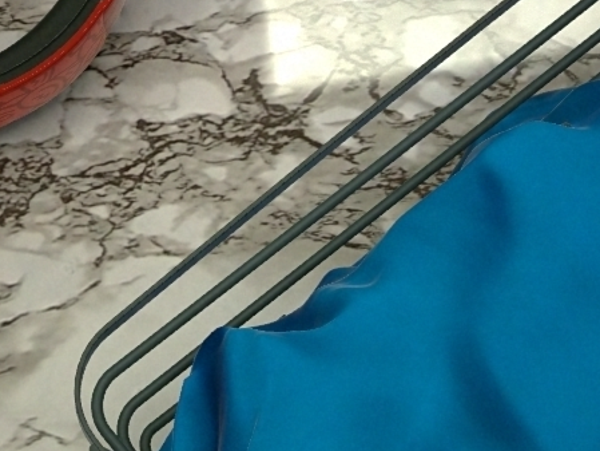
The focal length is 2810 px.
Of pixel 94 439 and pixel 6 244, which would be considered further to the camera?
pixel 6 244

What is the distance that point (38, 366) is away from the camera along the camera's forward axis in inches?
37.24

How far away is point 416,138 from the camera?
861 mm

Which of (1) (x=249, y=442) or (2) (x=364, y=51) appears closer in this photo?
(1) (x=249, y=442)

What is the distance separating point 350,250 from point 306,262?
7.7 centimetres

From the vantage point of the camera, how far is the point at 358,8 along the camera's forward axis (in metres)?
0.98

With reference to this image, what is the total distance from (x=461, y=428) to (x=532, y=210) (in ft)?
0.26

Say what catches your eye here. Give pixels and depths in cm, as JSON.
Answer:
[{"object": "red headphones", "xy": [31, 59], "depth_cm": 93.5}]

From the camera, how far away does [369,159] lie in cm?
96.2

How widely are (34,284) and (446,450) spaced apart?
0.22 m

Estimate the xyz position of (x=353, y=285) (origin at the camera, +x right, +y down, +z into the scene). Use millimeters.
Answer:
(16, 18, 826)

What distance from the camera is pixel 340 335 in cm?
80.5

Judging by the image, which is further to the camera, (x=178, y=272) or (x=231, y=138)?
(x=231, y=138)

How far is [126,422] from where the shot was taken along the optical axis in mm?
861

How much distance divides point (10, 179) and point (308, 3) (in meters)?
0.12

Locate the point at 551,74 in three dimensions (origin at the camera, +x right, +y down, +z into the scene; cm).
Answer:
(8.0, -4.8, 89.6)

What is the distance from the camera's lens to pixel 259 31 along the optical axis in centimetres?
97.8

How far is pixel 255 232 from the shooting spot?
0.96 meters
